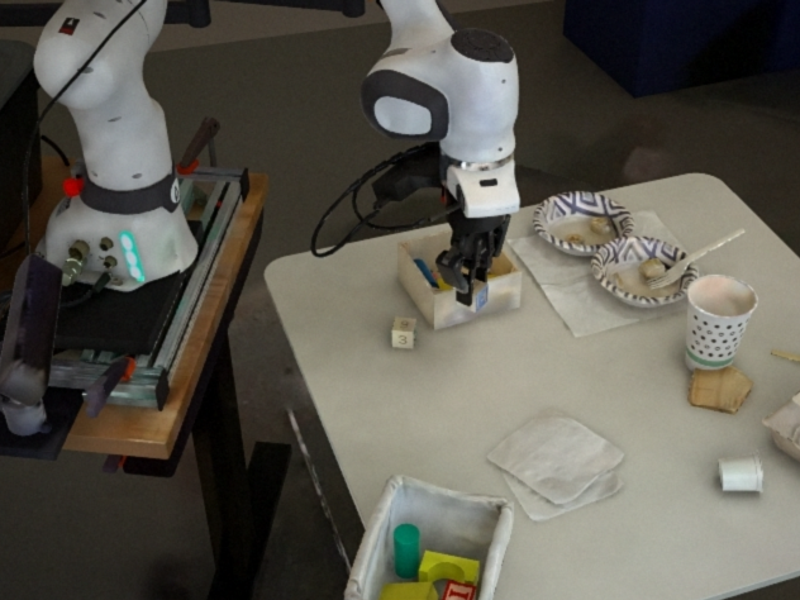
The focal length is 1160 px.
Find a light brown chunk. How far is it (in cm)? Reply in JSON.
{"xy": [713, 393], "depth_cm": 148.4}
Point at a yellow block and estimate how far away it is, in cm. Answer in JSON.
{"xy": [441, 568], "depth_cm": 125.6}
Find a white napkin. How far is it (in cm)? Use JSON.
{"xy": [572, 466], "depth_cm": 139.6}
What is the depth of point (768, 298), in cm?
164.5
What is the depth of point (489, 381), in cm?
151.9
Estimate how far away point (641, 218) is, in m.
1.79
